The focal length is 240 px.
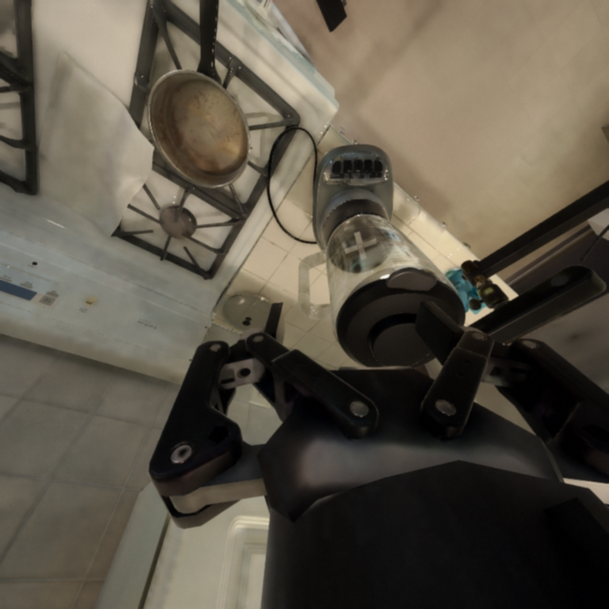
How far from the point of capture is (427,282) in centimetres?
22.2

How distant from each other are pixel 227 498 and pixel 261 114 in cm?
58.5

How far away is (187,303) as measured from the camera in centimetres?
68.9

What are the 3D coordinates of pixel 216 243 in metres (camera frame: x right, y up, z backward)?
(-0.234, 0.162, -0.652)

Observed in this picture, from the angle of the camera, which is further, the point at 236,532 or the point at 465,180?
the point at 465,180

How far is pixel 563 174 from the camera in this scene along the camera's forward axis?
1356 mm

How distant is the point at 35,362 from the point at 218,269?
16.26 inches

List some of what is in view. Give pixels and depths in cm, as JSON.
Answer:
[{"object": "burner grate", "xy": [158, 13], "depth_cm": 35.1}, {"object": "blender", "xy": [375, 181], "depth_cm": 43.3}, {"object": "white sheet", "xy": [96, 177], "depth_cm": 51.5}, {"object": "saucepan", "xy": [209, 143], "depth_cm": 45.3}]

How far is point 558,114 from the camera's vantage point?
1.18 m

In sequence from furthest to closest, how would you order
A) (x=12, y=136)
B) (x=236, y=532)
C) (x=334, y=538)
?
(x=12, y=136), (x=236, y=532), (x=334, y=538)

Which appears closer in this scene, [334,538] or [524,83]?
[334,538]

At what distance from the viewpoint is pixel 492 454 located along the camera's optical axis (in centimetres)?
6.6

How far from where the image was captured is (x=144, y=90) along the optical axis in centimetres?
40.4

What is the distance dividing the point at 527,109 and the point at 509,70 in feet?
0.68

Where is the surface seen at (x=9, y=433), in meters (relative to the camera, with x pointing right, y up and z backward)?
(-0.496, -0.217, -0.412)

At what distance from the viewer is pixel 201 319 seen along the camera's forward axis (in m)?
0.61

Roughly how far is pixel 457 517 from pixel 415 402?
50mm

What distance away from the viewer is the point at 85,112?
0.45 meters
